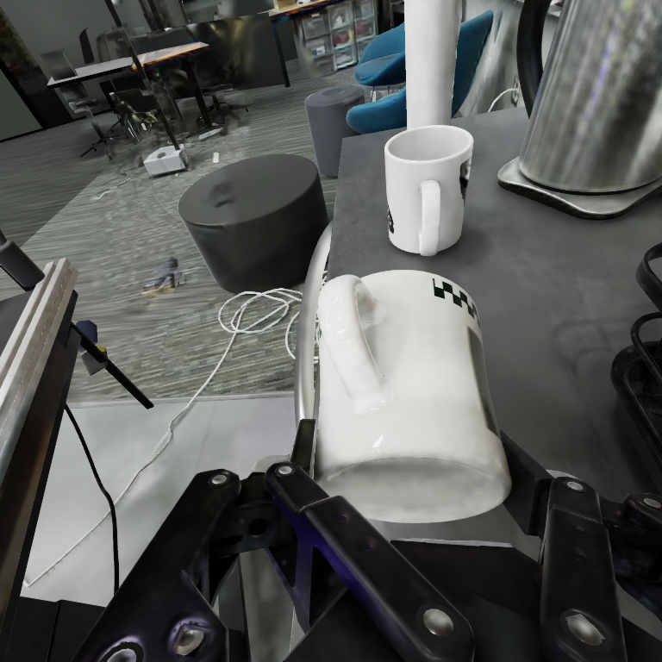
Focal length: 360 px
(1) how far the black dish rack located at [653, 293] from gripper fingers
Solution: ~141 mm
